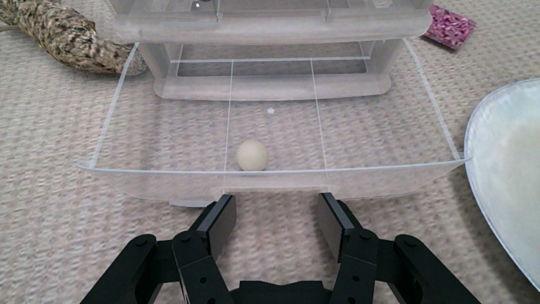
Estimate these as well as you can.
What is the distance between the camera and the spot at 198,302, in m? 0.074 metres.
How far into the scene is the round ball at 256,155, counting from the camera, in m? 0.154 metres.
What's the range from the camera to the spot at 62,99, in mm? 214 millimetres.
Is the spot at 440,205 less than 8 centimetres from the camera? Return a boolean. False
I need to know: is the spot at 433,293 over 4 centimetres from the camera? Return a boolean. True
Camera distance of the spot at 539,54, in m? 0.240 metres.
